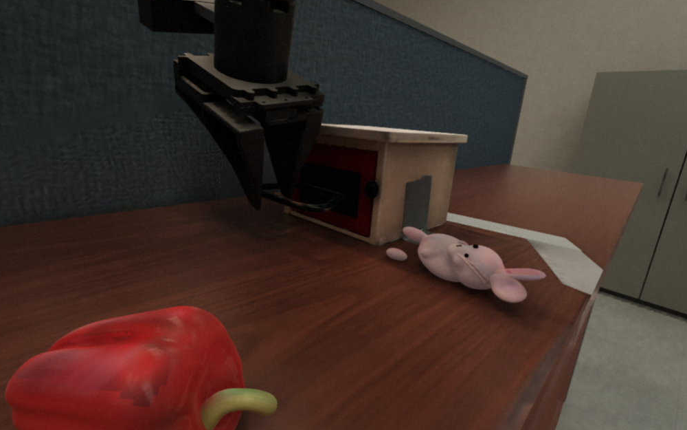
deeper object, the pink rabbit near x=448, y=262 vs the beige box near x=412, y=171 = the beige box
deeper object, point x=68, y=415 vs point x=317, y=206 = point x=317, y=206
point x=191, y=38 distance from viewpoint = 38.6cm
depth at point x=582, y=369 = 136.1cm
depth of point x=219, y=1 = 23.9cm
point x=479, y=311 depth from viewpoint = 22.6cm
